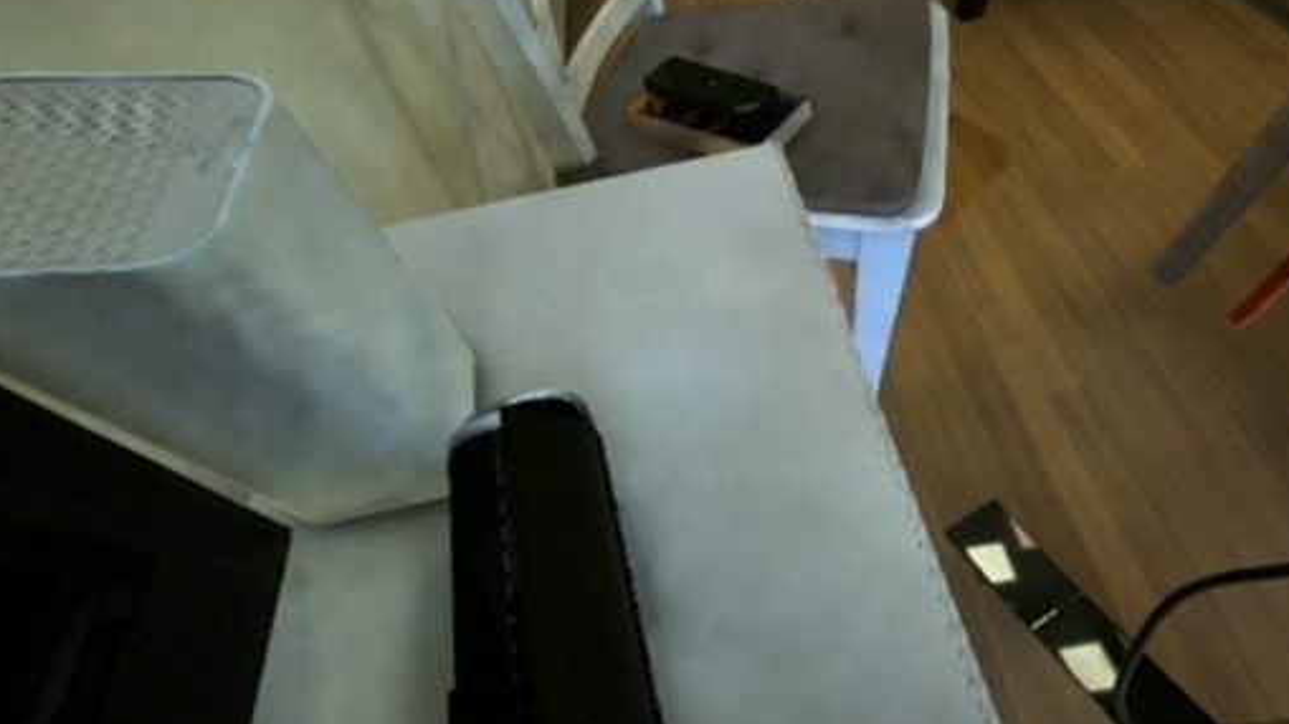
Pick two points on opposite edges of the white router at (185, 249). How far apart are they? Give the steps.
True size: about 13.6 cm
Opposite edges: (104, 422), (264, 83)
Apparent size = sqrt((264 - 104)^2 + (422 - 83)^2) = 375 px
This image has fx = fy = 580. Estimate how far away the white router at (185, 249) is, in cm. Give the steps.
Distance = focal length * true size / apparent size = 580 * 13.6 / 375 = 21.0 cm
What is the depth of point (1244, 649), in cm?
70.0
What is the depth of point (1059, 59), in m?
1.359
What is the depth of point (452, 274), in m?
0.414
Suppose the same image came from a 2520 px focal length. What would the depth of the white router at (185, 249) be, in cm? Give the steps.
Distance = focal length * true size / apparent size = 2520 * 13.6 / 375 = 91.4 cm
